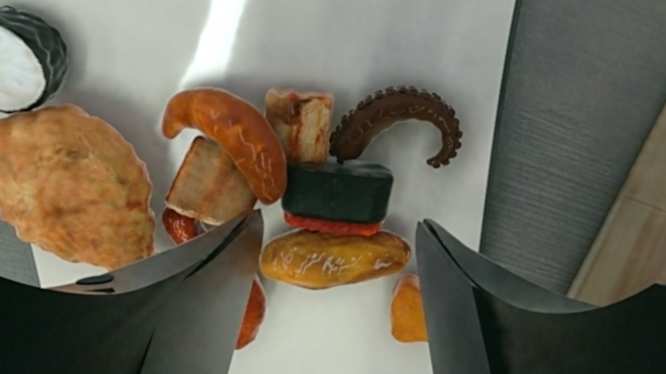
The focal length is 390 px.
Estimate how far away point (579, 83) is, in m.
0.19
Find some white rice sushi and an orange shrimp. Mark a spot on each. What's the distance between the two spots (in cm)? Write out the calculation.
White rice sushi: at (28, 51), depth ≈ 13.5 cm
Orange shrimp: at (263, 146), depth ≈ 15.2 cm
Offset in the image plane ≈ 8.4 cm
Depth offset = 15.2 - 13.5 = 1.7 cm
Distance = √(offset in the image plane² + depth offset²) = √(8.4² + 1.7²) = 8.6 cm
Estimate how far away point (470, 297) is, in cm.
8.5
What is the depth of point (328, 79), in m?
0.17
